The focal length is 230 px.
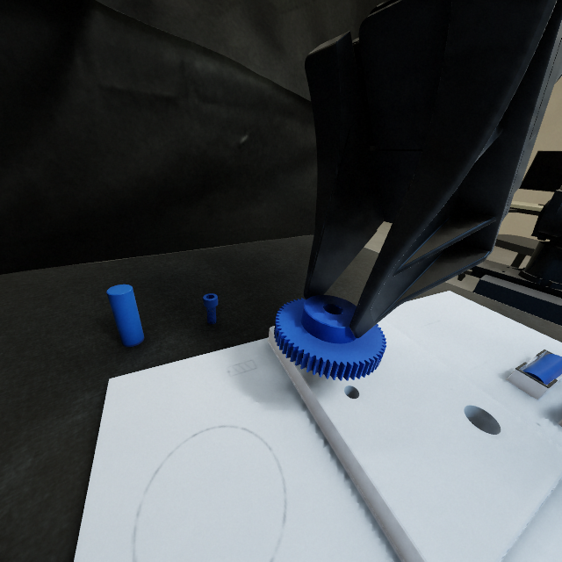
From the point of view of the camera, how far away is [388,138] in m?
0.113

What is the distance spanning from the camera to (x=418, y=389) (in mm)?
145

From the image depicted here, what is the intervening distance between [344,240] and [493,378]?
6.56 inches

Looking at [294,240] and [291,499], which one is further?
[294,240]

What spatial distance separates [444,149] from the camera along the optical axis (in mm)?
76

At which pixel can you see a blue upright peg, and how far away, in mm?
(122, 300), 165 mm

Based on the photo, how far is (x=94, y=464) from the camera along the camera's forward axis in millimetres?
108

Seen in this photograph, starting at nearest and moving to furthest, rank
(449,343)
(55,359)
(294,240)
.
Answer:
(55,359)
(449,343)
(294,240)

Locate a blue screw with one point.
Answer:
(212,299)

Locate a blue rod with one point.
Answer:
[553, 362]

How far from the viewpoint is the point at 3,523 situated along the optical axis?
0.094 meters

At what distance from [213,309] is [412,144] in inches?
7.32

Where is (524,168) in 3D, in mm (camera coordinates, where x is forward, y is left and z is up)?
(100, -106, 49)

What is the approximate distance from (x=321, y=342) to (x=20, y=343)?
232 mm

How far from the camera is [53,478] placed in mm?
108

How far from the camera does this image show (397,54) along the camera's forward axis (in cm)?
8.7

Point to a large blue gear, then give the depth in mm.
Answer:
(326,338), 116 mm

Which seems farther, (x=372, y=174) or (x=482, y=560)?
(x=372, y=174)

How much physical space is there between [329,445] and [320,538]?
3.6cm

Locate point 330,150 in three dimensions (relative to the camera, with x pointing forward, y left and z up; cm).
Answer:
(11.3, -2.5, 6.5)

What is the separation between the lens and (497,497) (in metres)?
0.099
